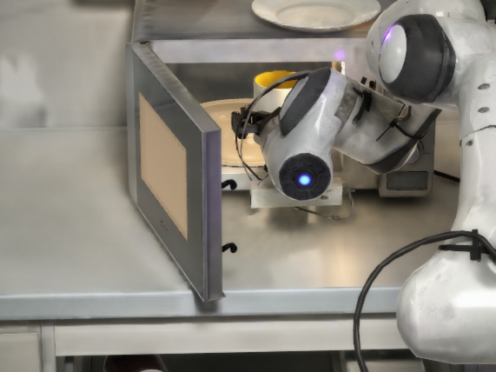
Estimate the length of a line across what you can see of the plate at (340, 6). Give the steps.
True size ~ 18.8 cm
Opposite edges: (252, 9), (380, 9)
Size in pixels = 380 - 252 = 128 px
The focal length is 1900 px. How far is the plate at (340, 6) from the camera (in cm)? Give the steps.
Depth = focal length * true size / size in pixels = 1900 * 18.8 / 128 = 279.1 cm
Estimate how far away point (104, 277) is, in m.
2.582
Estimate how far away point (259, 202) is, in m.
2.721
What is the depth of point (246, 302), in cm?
255.2
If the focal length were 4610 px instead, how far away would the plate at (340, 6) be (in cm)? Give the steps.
Depth = focal length * true size / size in pixels = 4610 * 18.8 / 128 = 677.1 cm
